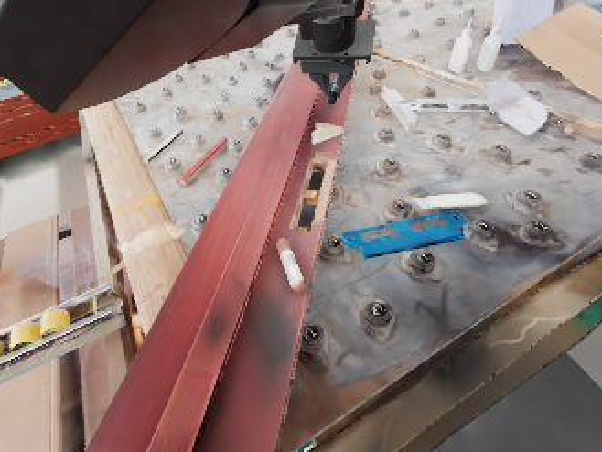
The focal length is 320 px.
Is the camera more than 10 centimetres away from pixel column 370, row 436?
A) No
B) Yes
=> B)
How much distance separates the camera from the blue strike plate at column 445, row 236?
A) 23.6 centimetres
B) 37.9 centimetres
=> B)
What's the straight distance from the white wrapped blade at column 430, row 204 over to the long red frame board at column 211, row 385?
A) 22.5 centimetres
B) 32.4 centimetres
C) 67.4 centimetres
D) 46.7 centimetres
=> B)
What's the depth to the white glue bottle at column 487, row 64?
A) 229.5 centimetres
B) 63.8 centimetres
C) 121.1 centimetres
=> B)
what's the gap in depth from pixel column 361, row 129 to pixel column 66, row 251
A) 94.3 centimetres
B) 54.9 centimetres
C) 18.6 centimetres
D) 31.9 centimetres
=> A)
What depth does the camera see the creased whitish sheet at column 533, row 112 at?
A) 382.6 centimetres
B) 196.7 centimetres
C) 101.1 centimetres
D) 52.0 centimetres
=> D)
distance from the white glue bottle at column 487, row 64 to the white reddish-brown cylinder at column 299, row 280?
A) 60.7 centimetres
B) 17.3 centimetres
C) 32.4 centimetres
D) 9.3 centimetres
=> A)
